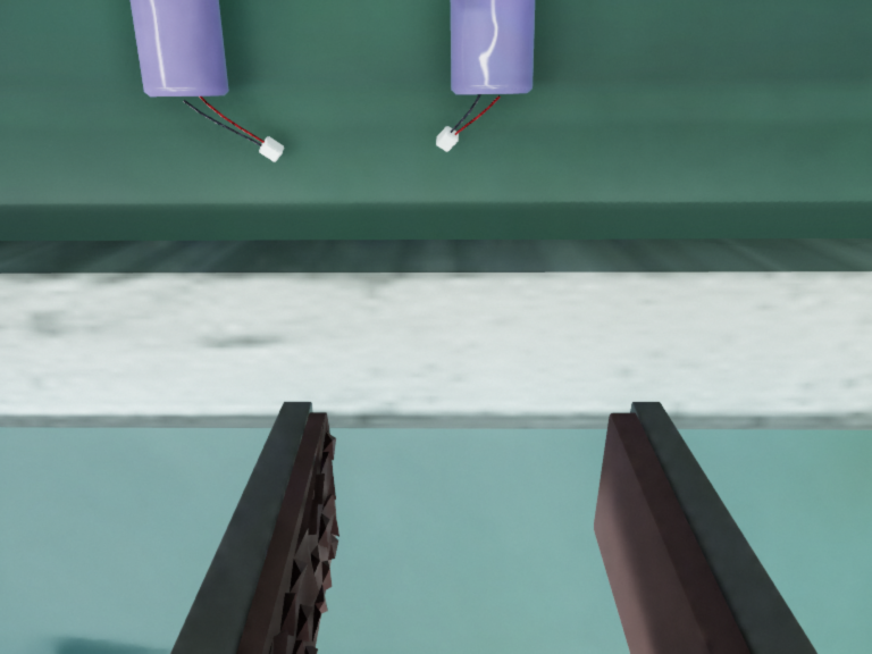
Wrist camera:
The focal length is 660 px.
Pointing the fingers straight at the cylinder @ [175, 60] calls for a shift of 0.059 meters to the left and 0.043 meters up.
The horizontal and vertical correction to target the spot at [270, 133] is 0.045 meters to the left and 0.025 meters up.
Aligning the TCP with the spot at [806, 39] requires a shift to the right.
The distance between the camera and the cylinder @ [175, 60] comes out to 0.138 meters.
